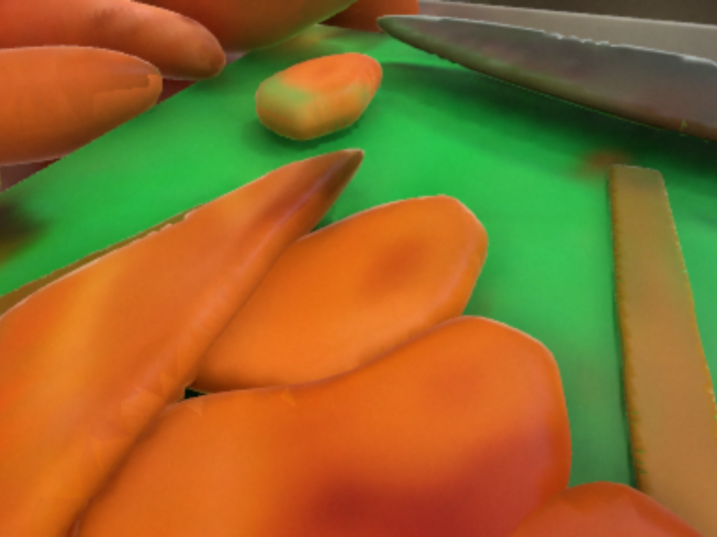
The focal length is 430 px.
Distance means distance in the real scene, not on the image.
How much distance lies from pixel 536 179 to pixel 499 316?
39 millimetres

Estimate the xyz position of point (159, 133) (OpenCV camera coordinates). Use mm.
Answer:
(-57, -38, 120)

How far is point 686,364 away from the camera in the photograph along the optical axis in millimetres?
63

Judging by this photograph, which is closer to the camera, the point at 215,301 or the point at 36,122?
the point at 215,301

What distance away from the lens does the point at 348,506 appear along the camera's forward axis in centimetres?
4.6

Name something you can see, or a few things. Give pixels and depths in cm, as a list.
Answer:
- carrot slice [376,278]: 6.7 cm

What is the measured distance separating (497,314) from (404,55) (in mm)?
108

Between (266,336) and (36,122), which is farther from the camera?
(36,122)

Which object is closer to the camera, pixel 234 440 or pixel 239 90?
pixel 234 440

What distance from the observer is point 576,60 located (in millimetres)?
109

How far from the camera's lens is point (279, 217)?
0.238 ft

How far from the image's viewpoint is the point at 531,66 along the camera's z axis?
0.358 ft

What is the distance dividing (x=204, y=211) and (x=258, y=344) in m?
0.03

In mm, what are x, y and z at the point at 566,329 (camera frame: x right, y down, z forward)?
(32, 9, 70)

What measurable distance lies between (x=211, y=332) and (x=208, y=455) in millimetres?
17

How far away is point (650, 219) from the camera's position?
83 millimetres

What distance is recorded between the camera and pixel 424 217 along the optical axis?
0.252 ft

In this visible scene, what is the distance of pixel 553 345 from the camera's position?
6.8cm
